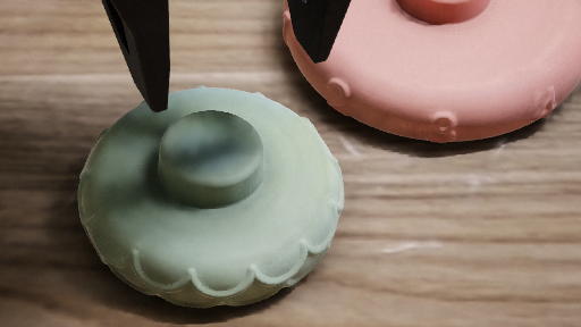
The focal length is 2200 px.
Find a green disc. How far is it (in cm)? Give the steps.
Position in the image: (217, 162)
Edge pixels: (78, 196), (343, 196)
Apparent span = 343 − 78 = 265 px
Actual span ≈ 6.6 cm
Depth = focal length × actual span / apparent span = 2200 × 6.6 / 265 = 54.8 cm
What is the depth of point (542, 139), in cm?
58.6
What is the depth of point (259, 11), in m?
0.615
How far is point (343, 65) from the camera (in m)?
0.579
